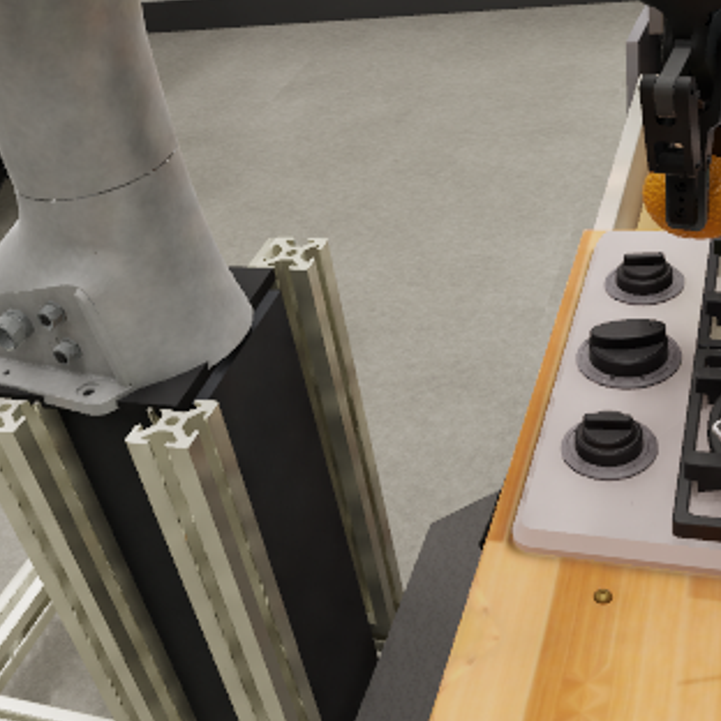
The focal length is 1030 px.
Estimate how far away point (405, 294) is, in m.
1.835
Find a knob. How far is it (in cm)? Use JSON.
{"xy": [611, 440], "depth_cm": 55.3}
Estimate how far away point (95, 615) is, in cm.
80.7
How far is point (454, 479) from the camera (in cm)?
143.3
